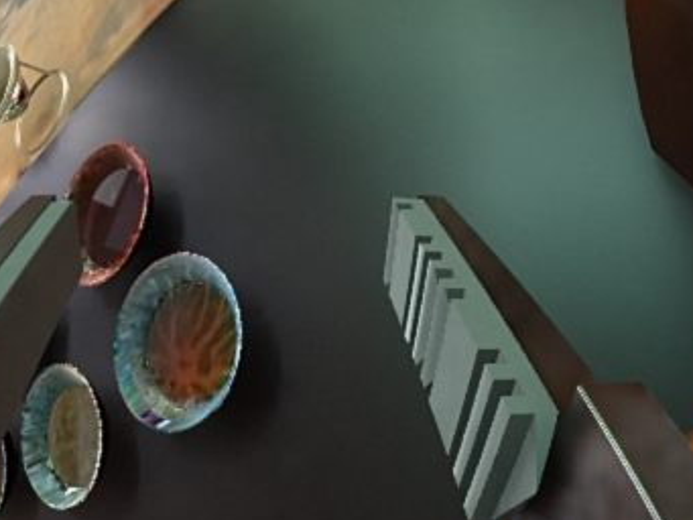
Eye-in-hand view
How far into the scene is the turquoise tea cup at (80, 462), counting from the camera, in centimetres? 29.9 centimetres.
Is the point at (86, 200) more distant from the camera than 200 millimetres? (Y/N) Y.
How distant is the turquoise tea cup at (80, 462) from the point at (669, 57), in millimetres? 330 millimetres.
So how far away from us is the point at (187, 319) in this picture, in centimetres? 27.7 centimetres.
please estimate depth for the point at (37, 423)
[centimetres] 31.9 centimetres.
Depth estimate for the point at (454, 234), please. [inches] 2.7 inches.
